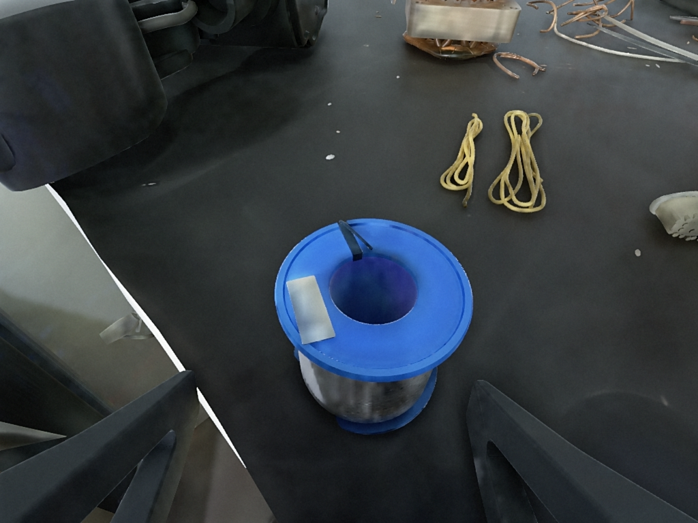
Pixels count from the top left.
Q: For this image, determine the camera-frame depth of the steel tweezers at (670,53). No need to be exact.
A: It's 30 centimeters away.
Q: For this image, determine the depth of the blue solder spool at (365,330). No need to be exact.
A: It's 9 centimeters away.
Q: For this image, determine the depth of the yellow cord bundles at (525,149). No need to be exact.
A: It's 21 centimeters away.
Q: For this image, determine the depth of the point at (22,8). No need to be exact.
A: It's 13 centimeters away.
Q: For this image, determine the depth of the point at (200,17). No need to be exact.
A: It's 21 centimeters away.
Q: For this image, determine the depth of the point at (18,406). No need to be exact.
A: It's 39 centimeters away.
